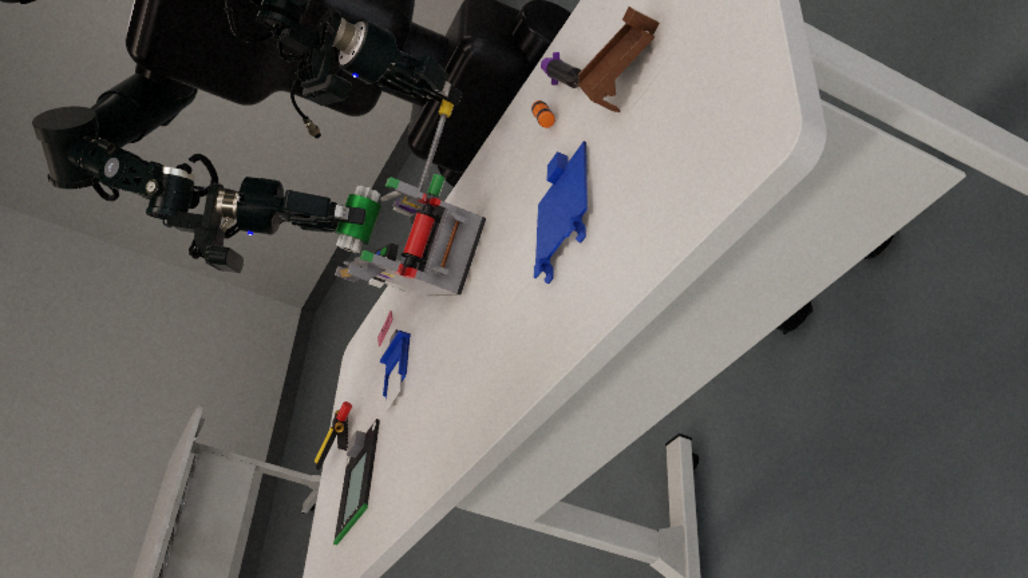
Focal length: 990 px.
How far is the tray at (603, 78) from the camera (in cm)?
100.9
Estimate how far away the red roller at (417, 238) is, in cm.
135.0
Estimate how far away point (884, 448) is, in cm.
158.7
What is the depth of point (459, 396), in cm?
120.8
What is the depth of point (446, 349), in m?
1.32
